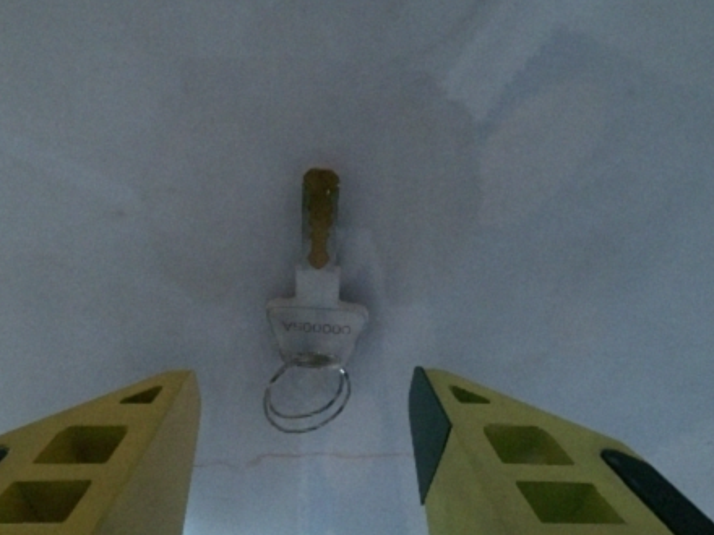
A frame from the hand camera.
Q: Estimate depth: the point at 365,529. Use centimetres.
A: About 18 cm
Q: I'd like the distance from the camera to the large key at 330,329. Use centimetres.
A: About 11 cm
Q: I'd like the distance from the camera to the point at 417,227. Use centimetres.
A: About 9 cm
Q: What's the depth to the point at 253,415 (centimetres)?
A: About 13 cm
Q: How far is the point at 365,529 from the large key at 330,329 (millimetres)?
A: About 116 mm
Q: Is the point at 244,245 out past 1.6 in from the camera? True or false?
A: True
